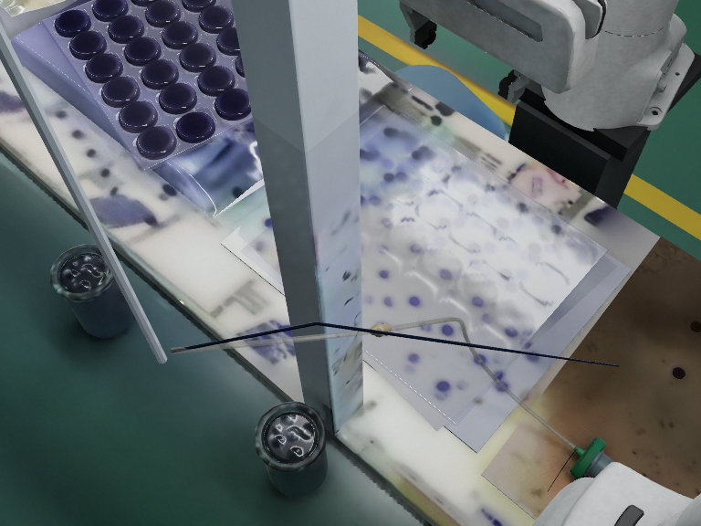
Quick one: depth of the dark cylinder at (294, 443)?
[a] 1191 mm [b] 723 mm
-> b
please estimate depth for the hose at (345, 333)
[a] 345 mm [b] 519 mm [c] 1177 mm [d] 782 mm
-> b
Out of the cover at (153, 15) and the surface at (278, 457), which one is the farther away?
[a] the surface at (278, 457) [b] the cover at (153, 15)
-> b
Guess how far the surface at (302, 123) is from the lens.
[a] 264 mm [b] 636 mm [c] 410 mm
-> c
Along the viewing direction, how far away is the tray at (101, 27)?
[a] 1079 mm [b] 612 mm
-> a
Report the depth value at the transparent sheet at (575, 317).
[a] 864 mm [b] 1276 mm
-> a
Looking at this photo, what's the depth of the surface at (517, 142)?
[a] 240 mm [b] 1088 mm [c] 511 mm [d] 113 mm
-> b
